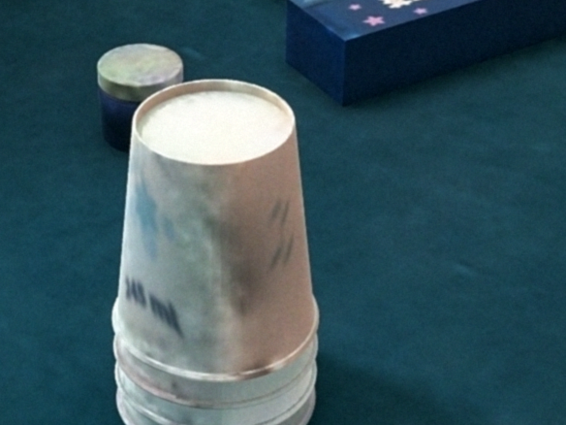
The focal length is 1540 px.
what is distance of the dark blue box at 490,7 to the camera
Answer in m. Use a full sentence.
The distance from the camera to the dark blue box at 490,7 is 0.765 metres.

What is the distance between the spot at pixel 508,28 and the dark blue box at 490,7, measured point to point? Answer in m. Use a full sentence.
Measured point to point, the spot at pixel 508,28 and the dark blue box at 490,7 are 0.020 metres apart.

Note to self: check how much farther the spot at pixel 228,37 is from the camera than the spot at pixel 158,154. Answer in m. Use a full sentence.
The depth gap between the spot at pixel 158,154 and the farther spot at pixel 228,37 is 0.312 metres.

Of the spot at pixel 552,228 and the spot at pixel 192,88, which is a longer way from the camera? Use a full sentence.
Comparing how far the spot at pixel 552,228 and the spot at pixel 192,88 are from the camera, the farther is the spot at pixel 552,228.

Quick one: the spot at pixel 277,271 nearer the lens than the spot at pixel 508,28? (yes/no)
yes

